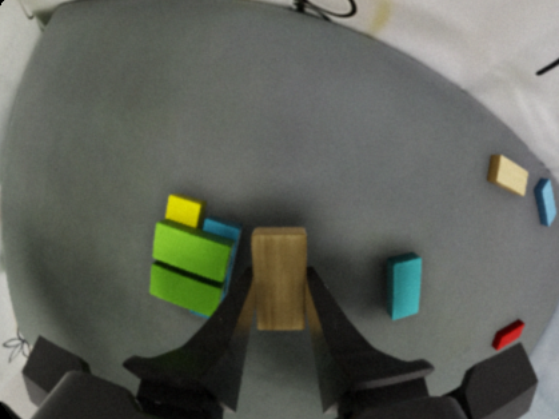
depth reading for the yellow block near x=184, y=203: 16.2 cm
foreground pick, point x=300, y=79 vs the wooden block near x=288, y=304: the wooden block near x=288, y=304
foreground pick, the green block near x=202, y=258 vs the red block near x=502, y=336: the green block
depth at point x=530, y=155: 15.9 cm
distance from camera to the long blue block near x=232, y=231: 16.4 cm
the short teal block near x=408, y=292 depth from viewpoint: 17.0 cm
